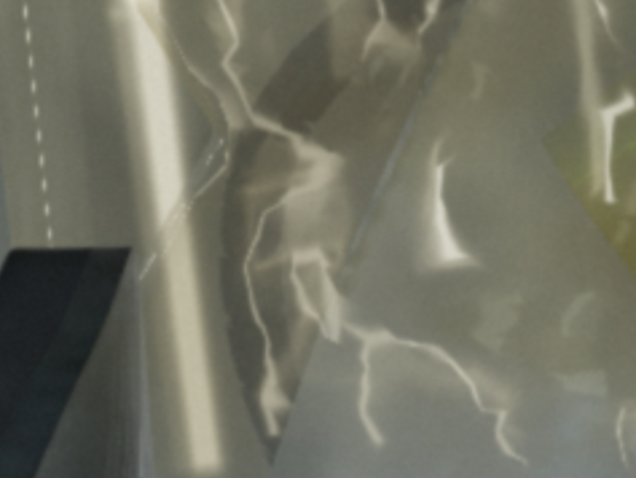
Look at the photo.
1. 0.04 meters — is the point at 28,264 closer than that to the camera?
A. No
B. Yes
A.
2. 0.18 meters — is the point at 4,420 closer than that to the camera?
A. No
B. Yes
B.
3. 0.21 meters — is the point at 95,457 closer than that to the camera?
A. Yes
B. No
A.
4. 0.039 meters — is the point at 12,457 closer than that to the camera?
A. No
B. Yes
A.
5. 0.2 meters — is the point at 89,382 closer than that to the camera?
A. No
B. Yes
B.
